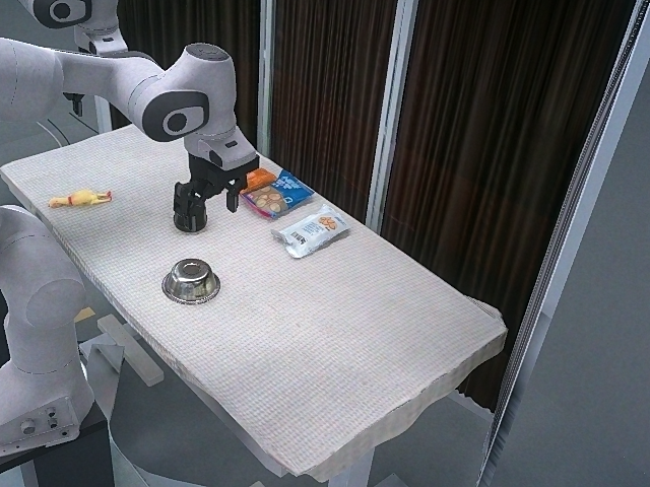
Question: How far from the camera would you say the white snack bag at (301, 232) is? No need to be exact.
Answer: approximately 1.9 meters

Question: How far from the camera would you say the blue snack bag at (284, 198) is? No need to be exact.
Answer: approximately 2.0 meters

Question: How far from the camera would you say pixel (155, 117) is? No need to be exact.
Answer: approximately 1.2 meters

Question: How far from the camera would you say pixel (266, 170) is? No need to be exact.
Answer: approximately 2.1 meters

